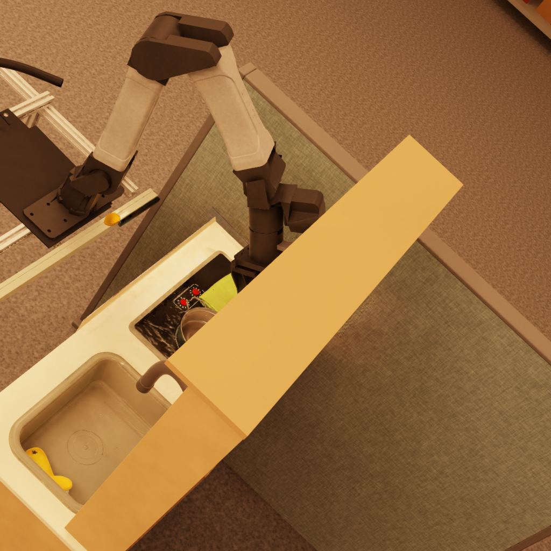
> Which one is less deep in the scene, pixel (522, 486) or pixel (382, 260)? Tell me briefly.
Going with pixel (382, 260).
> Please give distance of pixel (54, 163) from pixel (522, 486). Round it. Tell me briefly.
The distance is about 4 ft.
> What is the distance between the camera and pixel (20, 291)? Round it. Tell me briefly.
7 ft.
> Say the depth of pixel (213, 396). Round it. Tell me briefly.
The depth is 3 ft.
